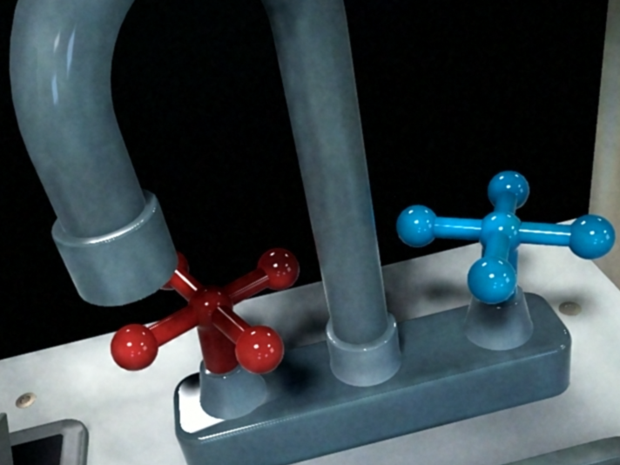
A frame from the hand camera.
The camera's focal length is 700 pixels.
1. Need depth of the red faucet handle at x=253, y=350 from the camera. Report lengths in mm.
178 mm
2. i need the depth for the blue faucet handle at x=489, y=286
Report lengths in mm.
182 mm
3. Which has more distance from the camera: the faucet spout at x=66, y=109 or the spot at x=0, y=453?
The faucet spout at x=66, y=109
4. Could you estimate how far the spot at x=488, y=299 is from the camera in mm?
185 mm
